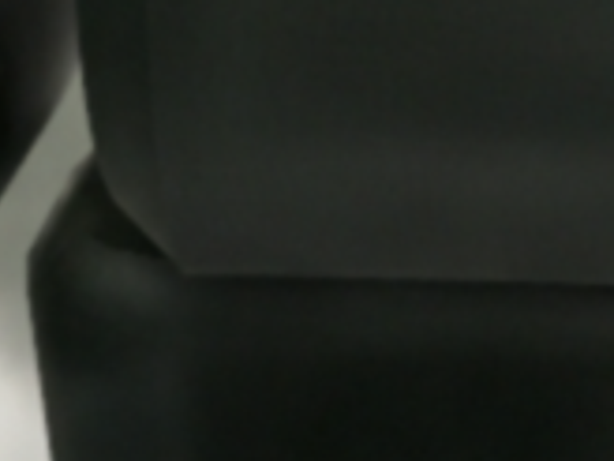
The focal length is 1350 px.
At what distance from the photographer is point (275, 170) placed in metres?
0.062

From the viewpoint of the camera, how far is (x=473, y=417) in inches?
2.77

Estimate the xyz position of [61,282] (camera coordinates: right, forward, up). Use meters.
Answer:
(-0.013, 0.073, -0.003)

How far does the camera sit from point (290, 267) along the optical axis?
0.224 feet

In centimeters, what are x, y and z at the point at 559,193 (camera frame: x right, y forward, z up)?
(1.2, 6.2, 0.2)

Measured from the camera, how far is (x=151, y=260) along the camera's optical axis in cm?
7.1

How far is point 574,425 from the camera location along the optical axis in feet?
0.231

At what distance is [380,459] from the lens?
0.072m

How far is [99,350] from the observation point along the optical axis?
0.235ft

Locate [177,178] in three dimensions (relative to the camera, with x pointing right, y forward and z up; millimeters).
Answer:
(-6, 62, 2)

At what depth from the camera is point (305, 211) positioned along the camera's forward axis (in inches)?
2.50

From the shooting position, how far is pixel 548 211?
2.46 inches
